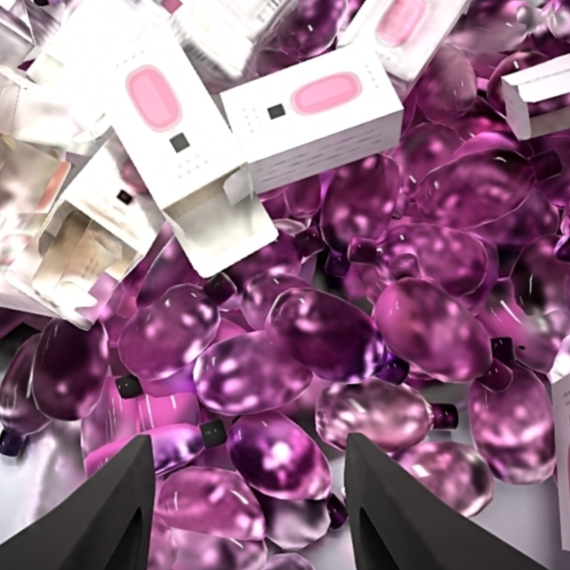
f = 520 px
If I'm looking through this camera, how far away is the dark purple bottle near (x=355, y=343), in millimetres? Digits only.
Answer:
250
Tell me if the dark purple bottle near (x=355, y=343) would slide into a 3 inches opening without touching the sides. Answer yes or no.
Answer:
Yes
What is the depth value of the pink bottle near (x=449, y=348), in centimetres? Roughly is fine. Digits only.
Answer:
24
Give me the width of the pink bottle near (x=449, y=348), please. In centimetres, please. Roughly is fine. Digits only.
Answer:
4
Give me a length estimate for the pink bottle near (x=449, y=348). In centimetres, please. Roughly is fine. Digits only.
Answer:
6
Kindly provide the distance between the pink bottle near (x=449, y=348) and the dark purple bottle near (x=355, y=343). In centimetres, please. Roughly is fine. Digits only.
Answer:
4
